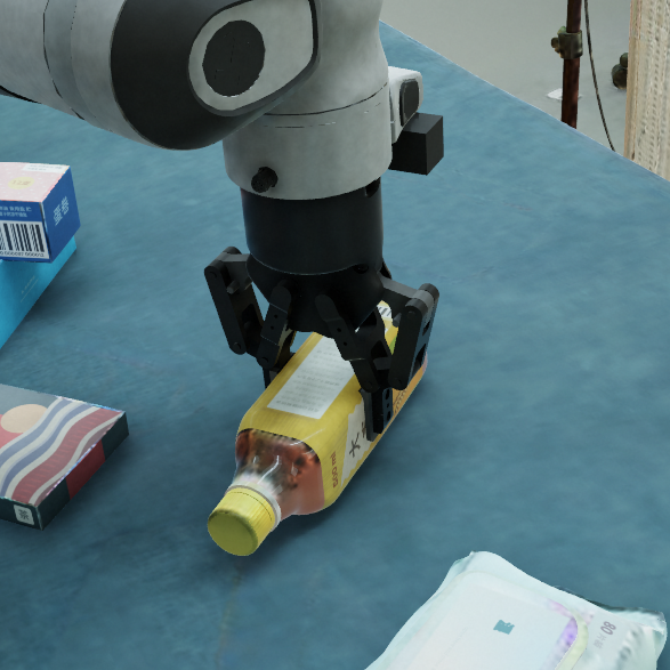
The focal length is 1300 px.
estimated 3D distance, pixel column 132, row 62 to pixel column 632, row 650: 335 millimetres
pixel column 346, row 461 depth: 739 millimetres
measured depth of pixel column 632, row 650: 580 millimetres
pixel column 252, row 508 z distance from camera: 685 millimetres
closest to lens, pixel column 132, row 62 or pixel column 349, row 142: pixel column 132, row 62
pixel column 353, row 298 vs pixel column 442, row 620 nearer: pixel column 442, row 620
